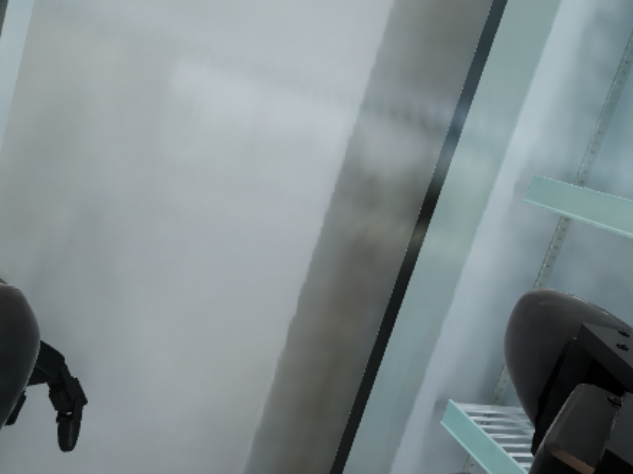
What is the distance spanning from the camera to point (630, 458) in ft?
0.182

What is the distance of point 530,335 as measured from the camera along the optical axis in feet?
0.339

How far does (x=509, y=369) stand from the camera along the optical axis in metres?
0.109

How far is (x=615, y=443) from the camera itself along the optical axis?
0.058 m

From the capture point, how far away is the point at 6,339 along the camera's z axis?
10.2 centimetres

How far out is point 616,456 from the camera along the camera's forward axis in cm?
5.6
